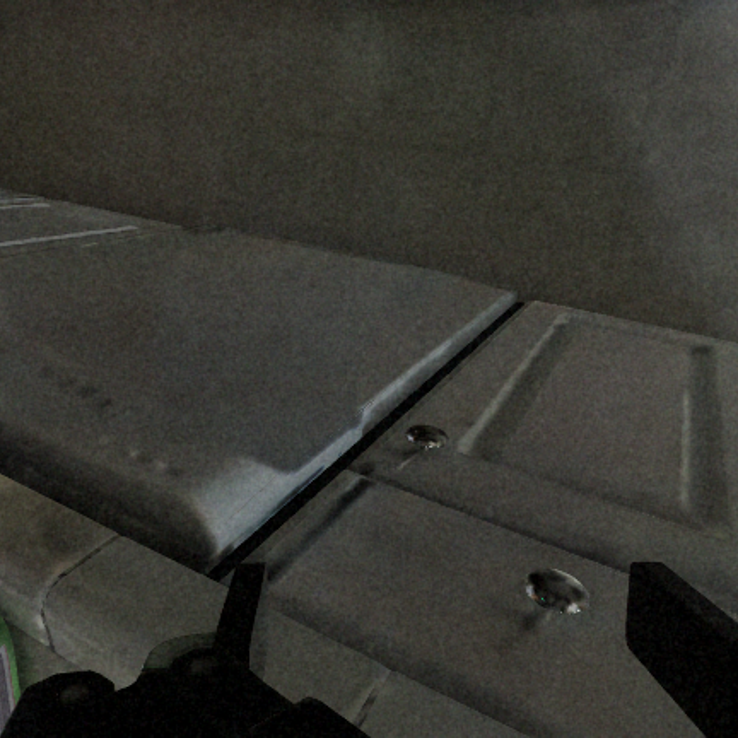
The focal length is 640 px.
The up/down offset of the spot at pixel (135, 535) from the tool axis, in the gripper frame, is 2.7 inches down.
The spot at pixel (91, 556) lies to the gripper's left.
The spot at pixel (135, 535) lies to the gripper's left.
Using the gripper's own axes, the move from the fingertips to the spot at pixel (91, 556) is 5.7 inches left, 2.5 inches down and 6.1 inches forward.
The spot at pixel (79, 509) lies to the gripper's left.
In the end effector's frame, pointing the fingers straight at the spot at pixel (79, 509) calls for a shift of 6.8 inches left and 2.4 inches down.
